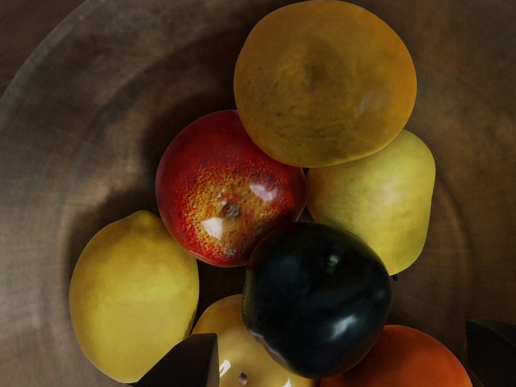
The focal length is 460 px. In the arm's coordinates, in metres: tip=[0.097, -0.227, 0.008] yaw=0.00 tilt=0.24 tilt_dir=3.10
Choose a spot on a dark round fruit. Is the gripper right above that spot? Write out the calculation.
Dark round fruit: at (333, 286)
Spot straight below the gripper: (348, 323)
Offset right in the picture ≈ -0.005 m
Offset up in the picture ≈ 0.013 m
Picture right, in the arm's axes = (cos(yaw), sin(yaw)) = (cos(0.00), sin(0.00)) = (1.000, 0.000)
Picture up, in the arm's axes = (-sin(yaw), cos(yaw)) = (0.000, 1.000)
Move = offset right × picture right + offset up × picture up = -0.005 × (1.000, 0.000) + 0.013 × (0.000, 1.000) = (-0.005, 0.013) m
Goal = tip + move = (0.097, -0.227) + (-0.005, 0.013) = (0.092, -0.214) m
Distance to move = √((-0.005)² + 0.013²) = 0.014 m
Lined up (within 0.02 m)? 0.014 < 0.02, so yes
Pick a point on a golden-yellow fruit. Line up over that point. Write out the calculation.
Golden-yellow fruit: at (302, 67)
Spot straight below the gripper: (348, 323)
Offset right in the picture ≈ -0.011 m
Offset up in the picture ≈ 0.100 m
Picture right, in the arm's axes = (cos(yaw), sin(yaw)) = (cos(0.00), sin(0.00)) = (1.000, 0.000)
Picture up, in the arm's axes = (-sin(yaw), cos(yaw)) = (0.000, 1.000)
Move = offset right × picture right + offset up × picture up = -0.011 × (1.000, 0.000) + 0.100 × (0.000, 1.000) = (-0.011, 0.100) m
Goal = tip + move = (0.097, -0.227) + (-0.011, 0.100) = (0.086, -0.127) m
Distance to move = √((-0.011)² + 0.100²) = 0.101 m
Lined up before the move (within 0.02 m)? 0.101 ≥ 0.02, so no
